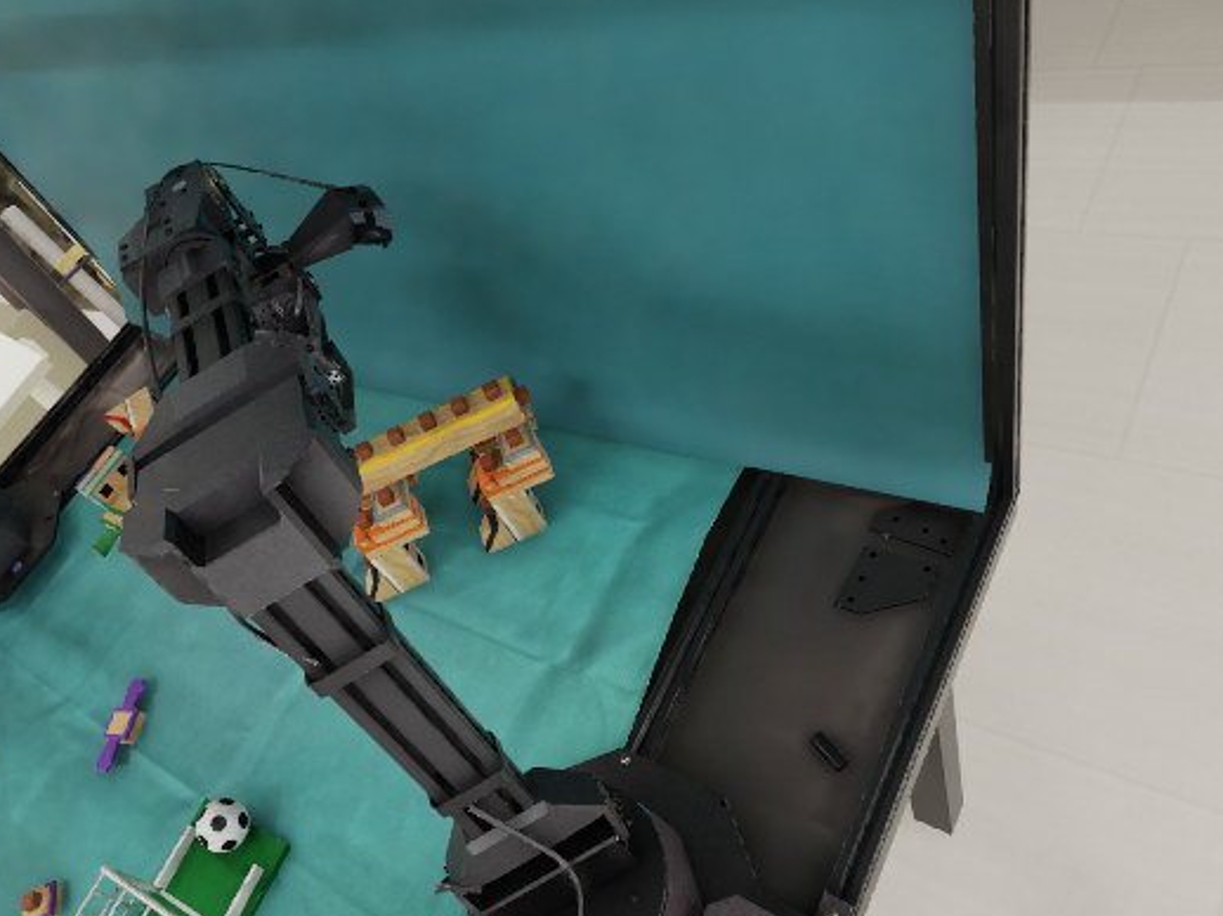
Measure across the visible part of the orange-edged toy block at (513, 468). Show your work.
Physical size: about 6.6 cm
Opposite edges: (479, 483), (547, 455)
Apparent size = sqrt((547 - 479)^2 + (483 - 455)^2) = 74 px
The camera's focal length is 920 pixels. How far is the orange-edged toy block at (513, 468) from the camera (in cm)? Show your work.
Depth = focal length * physical size / apparent size = 920 * 6.6 / 74 = 82.1 cm
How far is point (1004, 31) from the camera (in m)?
0.429
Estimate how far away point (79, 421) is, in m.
1.346
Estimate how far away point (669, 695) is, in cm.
71.9
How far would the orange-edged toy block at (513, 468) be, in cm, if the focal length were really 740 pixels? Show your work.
Depth = focal length * physical size / apparent size = 740 * 6.6 / 74 = 66.0 cm
